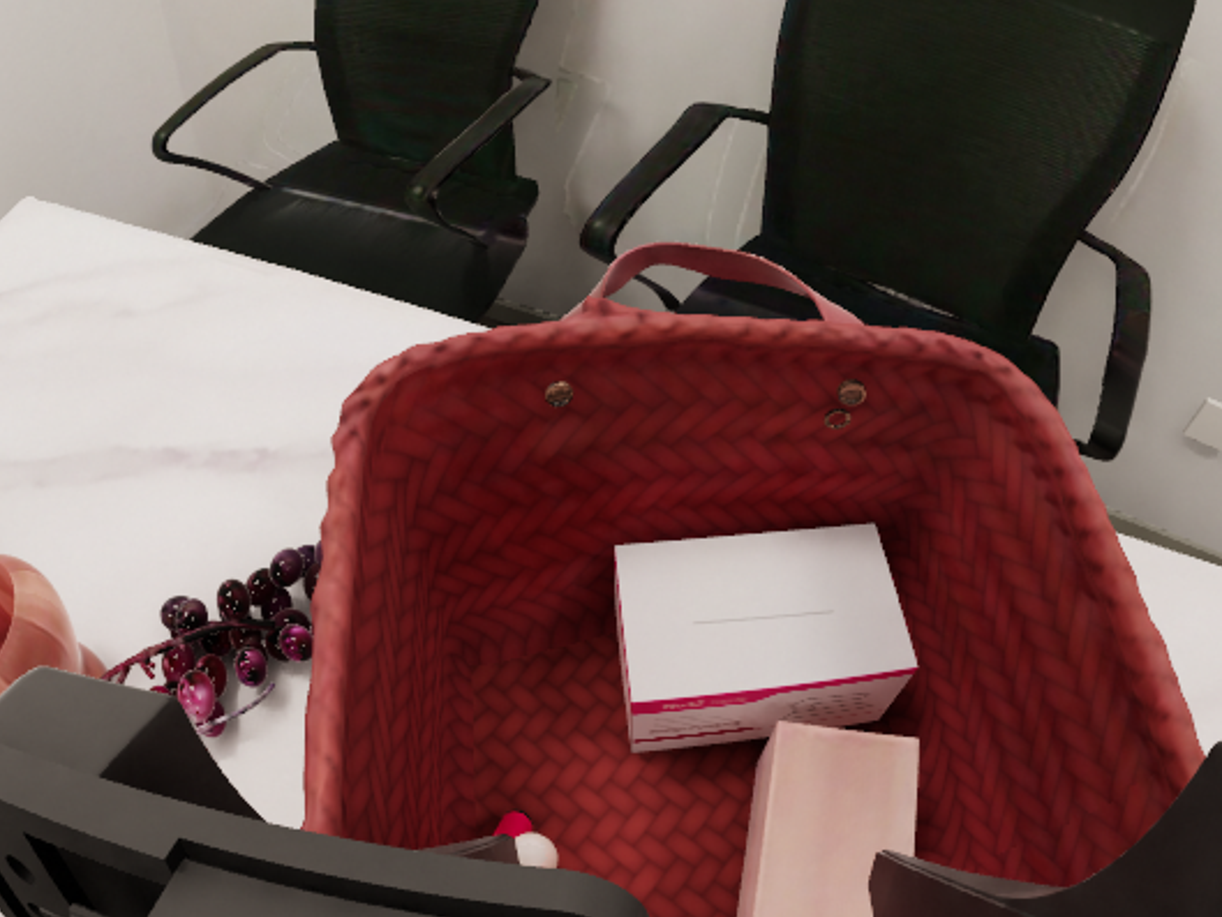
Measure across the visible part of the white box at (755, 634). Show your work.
Real span ≈ 12.4 cm
Edges: (619, 650), (902, 618)
Span in the image = √((902 - 619)² + (650 - 618)²) = 285 px
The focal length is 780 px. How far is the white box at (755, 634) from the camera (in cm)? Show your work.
Distance = focal length · real span / span in the image = 780 · 12.4 / 285 = 33.9 cm
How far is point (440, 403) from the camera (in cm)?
26.9
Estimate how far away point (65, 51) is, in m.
1.005
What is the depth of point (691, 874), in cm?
32.0
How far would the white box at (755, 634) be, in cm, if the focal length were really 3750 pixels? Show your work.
Distance = focal length · real span / span in the image = 3750 · 12.4 / 285 = 163.2 cm
